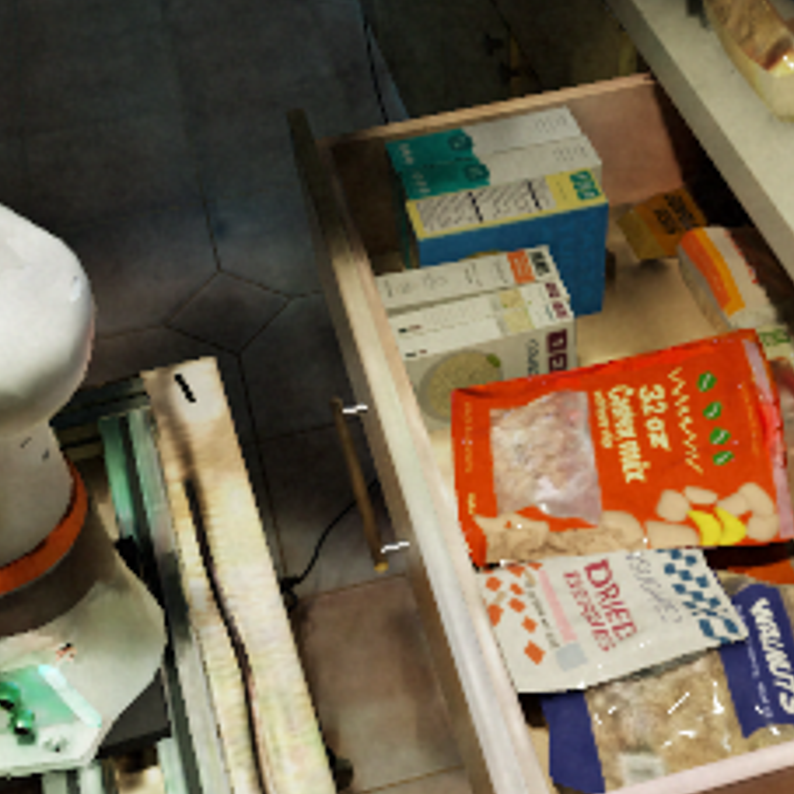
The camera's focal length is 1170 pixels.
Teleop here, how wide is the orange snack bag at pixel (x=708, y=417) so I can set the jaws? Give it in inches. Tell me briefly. Something like 10.3 inches.
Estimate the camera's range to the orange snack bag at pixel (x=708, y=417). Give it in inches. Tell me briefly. Estimated at 37.3 inches.
